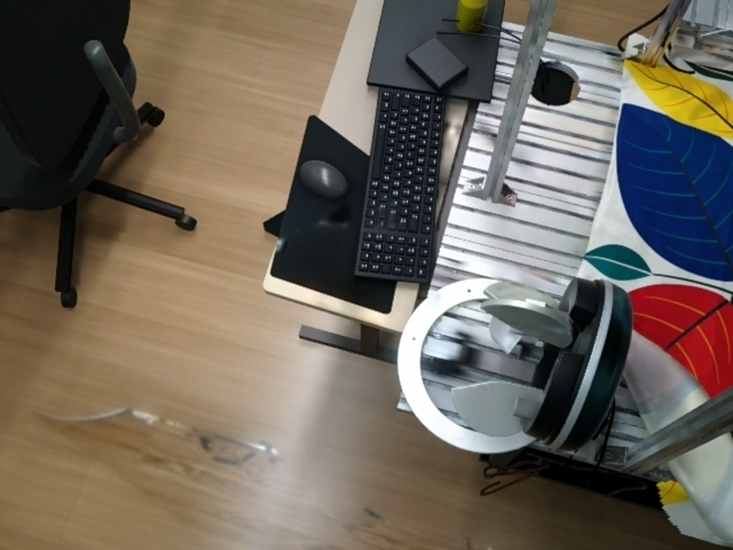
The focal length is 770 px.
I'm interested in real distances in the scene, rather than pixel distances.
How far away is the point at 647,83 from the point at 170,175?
52.52 inches

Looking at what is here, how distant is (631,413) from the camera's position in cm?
122.5

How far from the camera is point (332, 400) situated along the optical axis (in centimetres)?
196.4

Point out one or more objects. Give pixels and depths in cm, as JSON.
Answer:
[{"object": "keyboard", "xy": [395, 186], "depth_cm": 135.7}, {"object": "mouse", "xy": [329, 187], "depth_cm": 135.1}, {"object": "power brick", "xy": [426, 60], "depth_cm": 142.6}]

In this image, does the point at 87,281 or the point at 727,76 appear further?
the point at 87,281

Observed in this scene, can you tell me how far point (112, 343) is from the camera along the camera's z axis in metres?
2.020

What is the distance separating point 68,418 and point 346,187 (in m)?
1.058

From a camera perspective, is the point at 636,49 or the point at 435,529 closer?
the point at 636,49

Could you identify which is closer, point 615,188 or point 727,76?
point 615,188

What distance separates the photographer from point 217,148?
7.372ft

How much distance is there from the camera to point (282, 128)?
2.273 meters

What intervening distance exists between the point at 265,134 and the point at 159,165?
0.317 metres

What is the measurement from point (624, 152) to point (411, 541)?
102.8 centimetres

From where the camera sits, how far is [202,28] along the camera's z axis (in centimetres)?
241.4

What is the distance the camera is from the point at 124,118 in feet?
5.400

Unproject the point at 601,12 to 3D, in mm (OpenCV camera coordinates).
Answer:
(746, -833, 2443)

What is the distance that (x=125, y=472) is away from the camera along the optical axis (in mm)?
1894

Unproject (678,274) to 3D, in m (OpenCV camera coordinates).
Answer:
(0.527, -0.001, 1.302)
